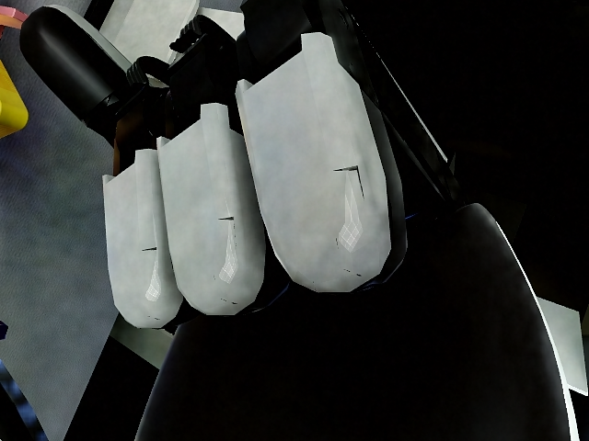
Checking: how far is the point at (423, 345) from my camera right now? Give it in meters. Leave out the unit.
0.062
How far back from the lens is the point at (451, 268)? Give it in meters. Leave out the unit.
0.069
The point at (197, 134) from the point at (423, 345), distance? Give it in meters. Leave out the unit.
0.048
Which sits in front relative to the camera, the point at (28, 172) or the point at (95, 205)?
point at (28, 172)
Estimate the camera's range to the point at (64, 89). Give it in meters. Leave out the unit.
0.104
The point at (386, 123) closer than 0.1 m to the lens?
yes
